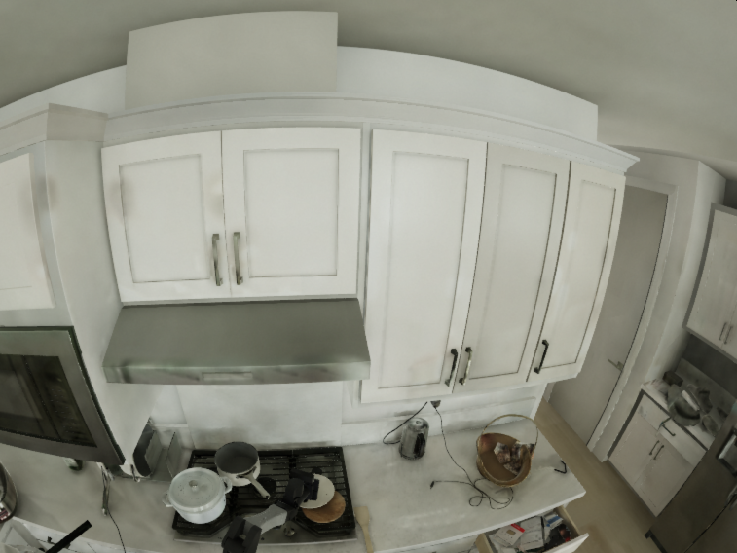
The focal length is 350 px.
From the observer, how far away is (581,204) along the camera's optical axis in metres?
1.108

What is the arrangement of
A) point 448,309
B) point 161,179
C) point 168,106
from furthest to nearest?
1. point 448,309
2. point 161,179
3. point 168,106

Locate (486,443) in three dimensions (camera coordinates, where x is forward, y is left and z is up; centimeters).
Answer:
(158.2, -63.0, -85.0)

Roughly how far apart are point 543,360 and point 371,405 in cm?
71.9

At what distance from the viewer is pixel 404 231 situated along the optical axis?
3.311 ft

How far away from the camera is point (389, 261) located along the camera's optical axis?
1030mm

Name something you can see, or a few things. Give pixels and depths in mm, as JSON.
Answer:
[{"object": "cabinet door", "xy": [157, 235], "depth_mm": 858}]

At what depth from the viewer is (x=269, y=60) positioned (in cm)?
79.2

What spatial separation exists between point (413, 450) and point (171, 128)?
1635mm

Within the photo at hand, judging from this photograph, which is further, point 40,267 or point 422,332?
point 422,332

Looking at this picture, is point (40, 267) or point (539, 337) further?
point (539, 337)

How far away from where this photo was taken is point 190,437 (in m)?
1.422

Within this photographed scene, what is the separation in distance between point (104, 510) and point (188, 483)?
0.474 metres

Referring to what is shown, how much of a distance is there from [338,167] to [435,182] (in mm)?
287

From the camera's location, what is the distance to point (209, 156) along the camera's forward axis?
822 millimetres

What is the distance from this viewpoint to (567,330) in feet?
4.202

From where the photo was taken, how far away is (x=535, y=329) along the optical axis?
48.32 inches

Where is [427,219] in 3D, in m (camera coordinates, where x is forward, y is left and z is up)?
(1.012, -0.177, 0.170)
